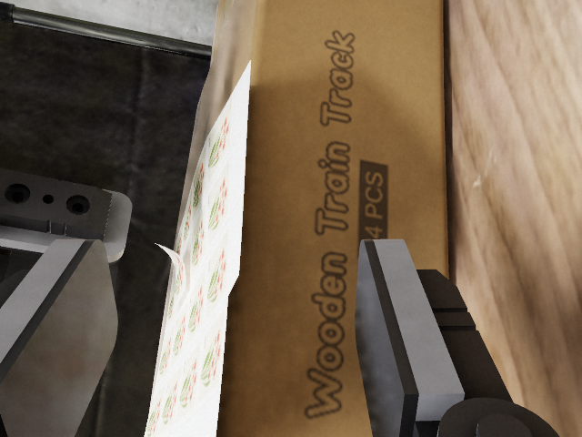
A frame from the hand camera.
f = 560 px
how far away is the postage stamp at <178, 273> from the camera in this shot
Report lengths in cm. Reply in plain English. The distance from the camera to the postage stamp at <178, 273> comes out to 20.3 cm.
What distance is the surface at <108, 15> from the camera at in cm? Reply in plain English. The camera is separated from the surface at <108, 15> by 100.4 cm.
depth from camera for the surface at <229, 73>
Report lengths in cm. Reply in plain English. By my estimate, the surface at <229, 73> is 19.9 cm from the camera.
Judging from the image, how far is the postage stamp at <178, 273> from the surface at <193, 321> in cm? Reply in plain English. The real-world distance between the postage stamp at <178, 273> and the surface at <193, 321> is approximately 3.6 cm.
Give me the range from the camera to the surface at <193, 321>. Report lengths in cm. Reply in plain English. Seen from the camera, the surface at <193, 321> lies at a depth of 17.0 cm.
